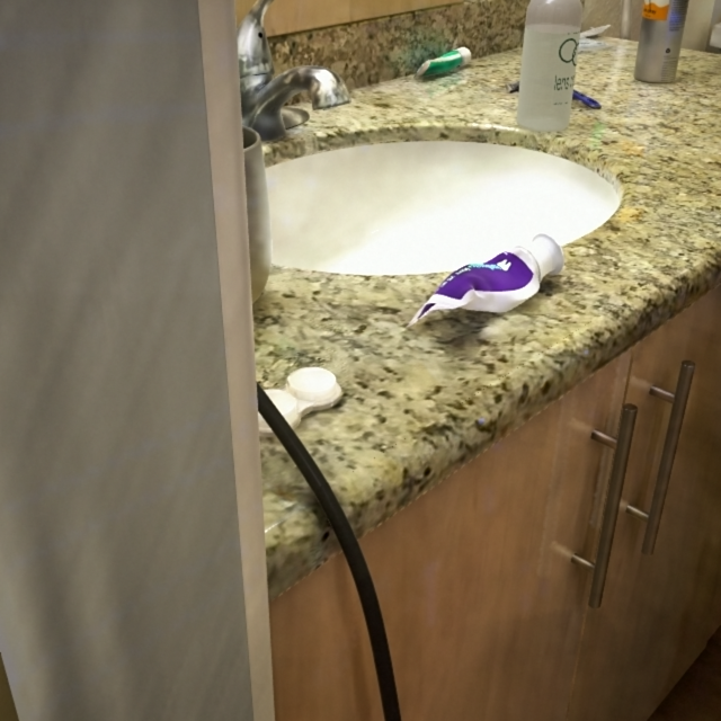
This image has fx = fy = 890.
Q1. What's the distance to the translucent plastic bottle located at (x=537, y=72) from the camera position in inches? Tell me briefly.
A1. That's 36.0 inches.

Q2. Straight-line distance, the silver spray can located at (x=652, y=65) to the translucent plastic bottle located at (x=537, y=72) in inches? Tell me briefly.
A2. About 11.4 inches, straight-line.

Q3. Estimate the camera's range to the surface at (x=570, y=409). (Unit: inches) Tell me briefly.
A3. The surface at (x=570, y=409) sits about 25.4 inches away.

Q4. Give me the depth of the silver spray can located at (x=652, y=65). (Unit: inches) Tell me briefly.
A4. I'd estimate 44.2 inches.

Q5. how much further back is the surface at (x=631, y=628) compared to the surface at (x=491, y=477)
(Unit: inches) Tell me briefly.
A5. Close to 14.8 inches.

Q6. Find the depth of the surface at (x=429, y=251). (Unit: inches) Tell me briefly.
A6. The surface at (x=429, y=251) sits about 39.5 inches away.

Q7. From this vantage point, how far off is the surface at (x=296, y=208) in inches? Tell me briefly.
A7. Roughly 38.4 inches from the viewpoint.

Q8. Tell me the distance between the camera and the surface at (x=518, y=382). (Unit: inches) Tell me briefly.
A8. The depth is 20.3 inches.

